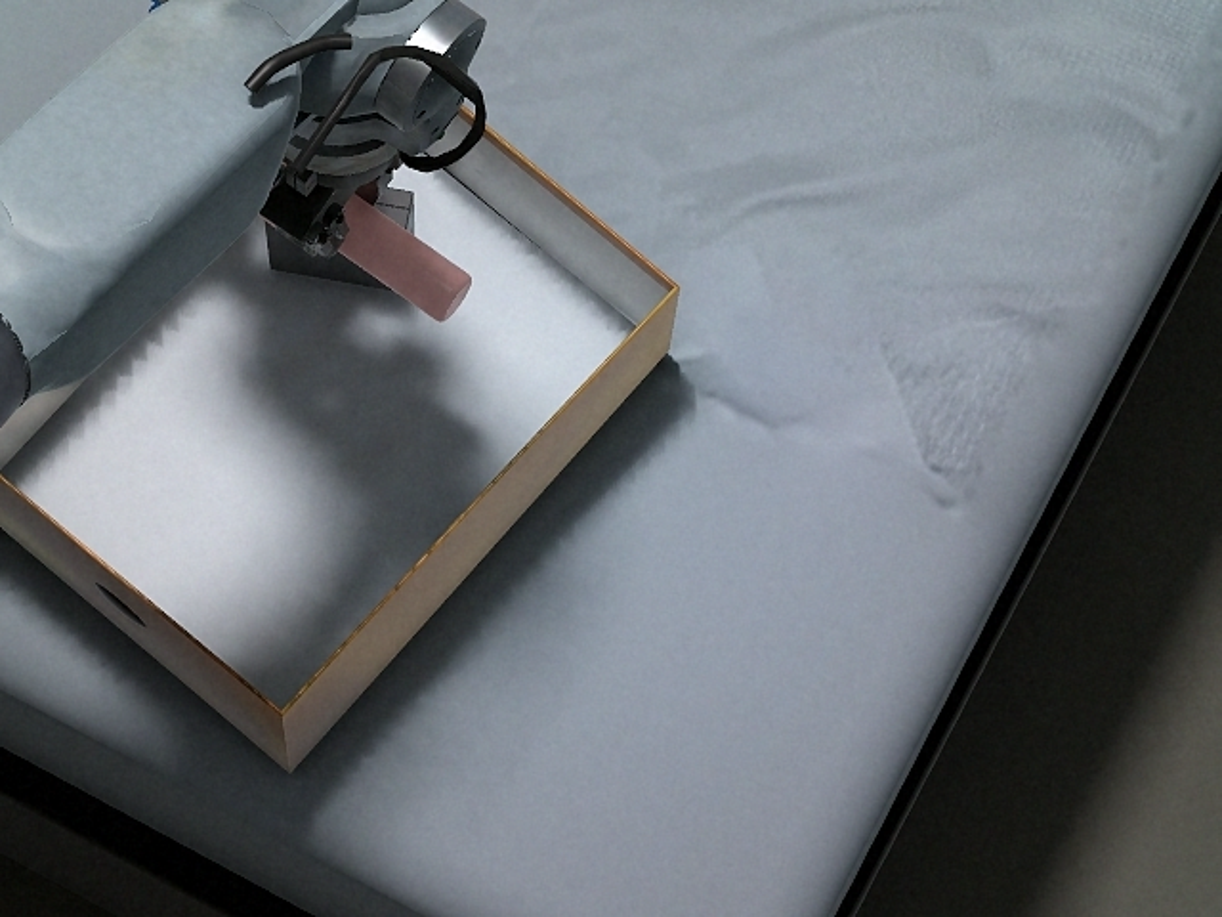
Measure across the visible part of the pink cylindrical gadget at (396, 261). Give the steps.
Real span ≈ 2.6 cm
Edges: (382, 282), (414, 237)
Span in the image = √((414 - 382)² + (282 - 237)²) = 55 px
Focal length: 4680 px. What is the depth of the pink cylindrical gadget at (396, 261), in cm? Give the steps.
Depth = focal length × real span / span in the image = 4680 × 2.6 / 55 = 221.2 cm
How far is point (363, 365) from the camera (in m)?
2.37
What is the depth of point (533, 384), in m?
2.37
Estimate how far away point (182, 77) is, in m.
1.83
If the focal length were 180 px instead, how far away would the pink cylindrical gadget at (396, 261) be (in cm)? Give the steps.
Depth = focal length × real span / span in the image = 180 × 2.6 / 55 = 8.5 cm
